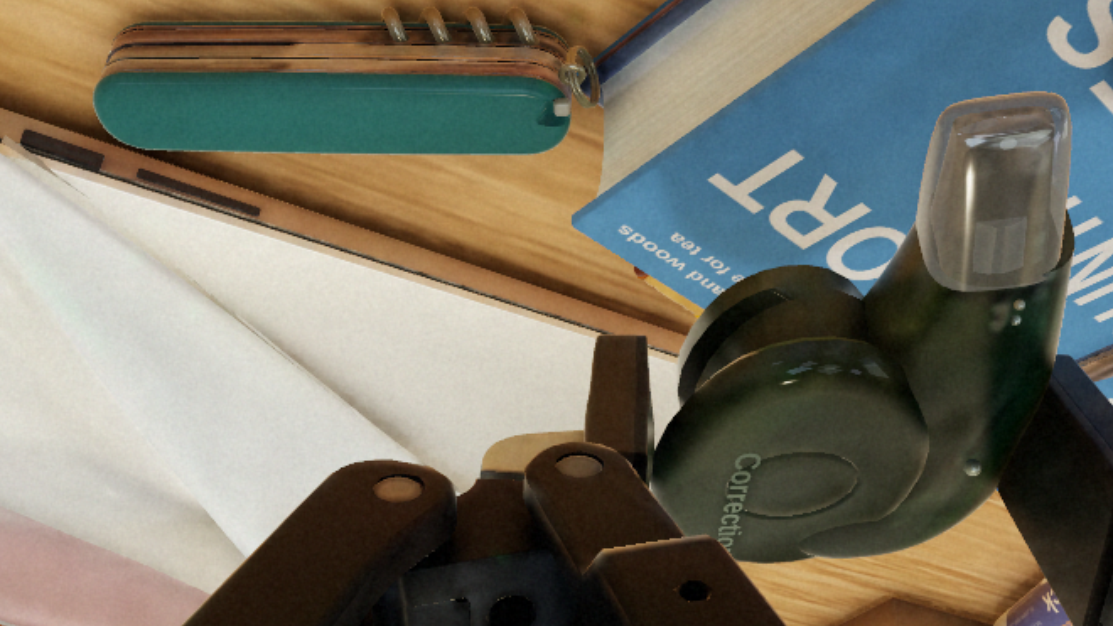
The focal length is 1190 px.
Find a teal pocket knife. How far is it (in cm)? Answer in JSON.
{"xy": [289, 61], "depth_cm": 21.3}
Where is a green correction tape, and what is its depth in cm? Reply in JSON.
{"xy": [924, 402], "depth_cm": 14.4}
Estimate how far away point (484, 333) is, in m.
0.273
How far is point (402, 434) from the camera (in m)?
0.309
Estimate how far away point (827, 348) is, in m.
0.137
